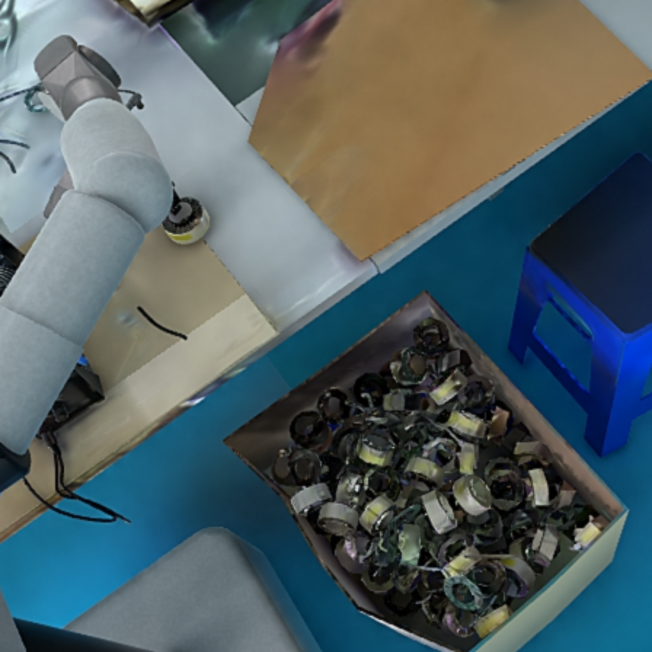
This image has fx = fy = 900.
<question>What's the depth of the brown cardboard sheet at 350,140 in this frame in m?</question>
<answer>Around 1.37 m</answer>
<question>What's the depth of the spot at 409,304 in this frame in m?</question>
<answer>Around 1.60 m</answer>
<question>What's the depth of the blue plastic stool at 598,268 in this frame in m?</question>
<answer>Around 1.49 m</answer>
